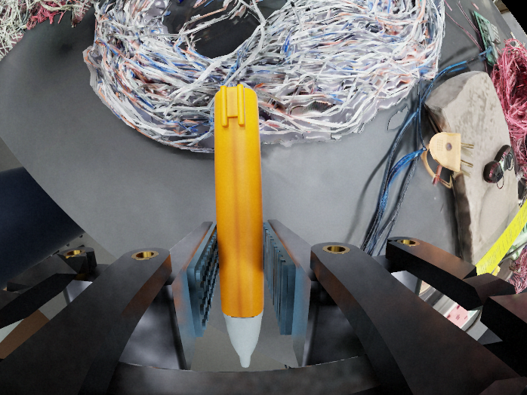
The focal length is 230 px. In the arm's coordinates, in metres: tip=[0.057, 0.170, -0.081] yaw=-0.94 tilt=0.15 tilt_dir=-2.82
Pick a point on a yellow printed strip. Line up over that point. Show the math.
Yellow printed strip: at (484, 259)
Where the gripper would land: (241, 241)
Gap right in the picture ≈ 0.268 m
Gap up in the picture ≈ -0.052 m
Picture right, in the arm's axes = (cos(yaw), sin(yaw)) = (cos(-0.94), sin(-0.94)) = (0.590, -0.808)
Picture up, in the arm's axes = (-sin(yaw), cos(yaw)) = (0.808, 0.590)
Move = gap right × picture right + gap up × picture up = 0.268 × (0.590, -0.808) + (-0.052) × (0.808, 0.590) = (0.116, -0.247) m
Target = tip + move = (0.057, 0.170) + (0.116, -0.247) = (0.173, -0.077) m
Distance to move = √(0.116² + (-0.247)²) = 0.273 m
Already lined up (within 0.02 m)? 0.273 ≥ 0.02, so no
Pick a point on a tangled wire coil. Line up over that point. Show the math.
Tangled wire coil: at (349, 54)
Where the gripper would land: (241, 241)
Gap right in the picture ≈ 0.077 m
Gap up in the picture ≈ 0.115 m
Picture right, in the arm's axes = (cos(yaw), sin(yaw)) = (cos(-0.94), sin(-0.94)) = (0.590, -0.808)
Picture up, in the arm's axes = (-sin(yaw), cos(yaw)) = (0.808, 0.590)
Move = gap right × picture right + gap up × picture up = 0.077 × (0.590, -0.808) + 0.115 × (0.808, 0.590) = (0.138, 0.006) m
Target = tip + move = (0.057, 0.170) + (0.138, 0.006) = (0.195, 0.176) m
Distance to move = √(0.138² + 0.006²) = 0.138 m
Already lined up (within 0.02 m)? 0.138 ≥ 0.02, so no
